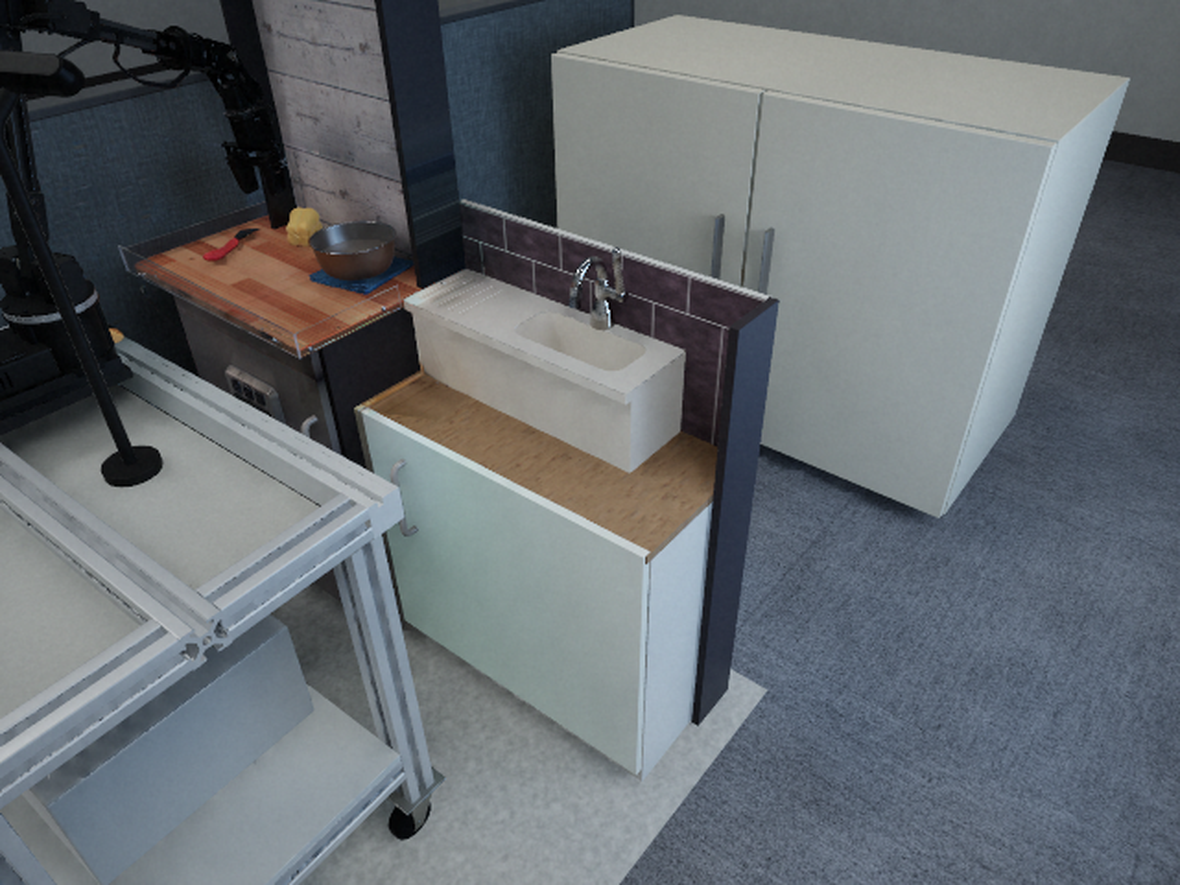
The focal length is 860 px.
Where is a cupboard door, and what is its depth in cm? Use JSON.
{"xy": [565, 637], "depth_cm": 111.6}
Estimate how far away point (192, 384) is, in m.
1.005
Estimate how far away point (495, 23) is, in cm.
171.4
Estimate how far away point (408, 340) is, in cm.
120.2
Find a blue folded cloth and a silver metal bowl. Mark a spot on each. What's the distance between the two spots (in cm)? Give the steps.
Blue folded cloth: pixel (365, 290), depth ≈ 116.8 cm
Silver metal bowl: pixel (371, 257), depth ≈ 116.9 cm
Offset across the image ≈ 4.6 cm
Depth offset = 116.9 − 116.8 = 0.1 cm
Distance = √(offset across the image² + depth offset²) = √(4.6² + 0.1²) = 4.6 cm
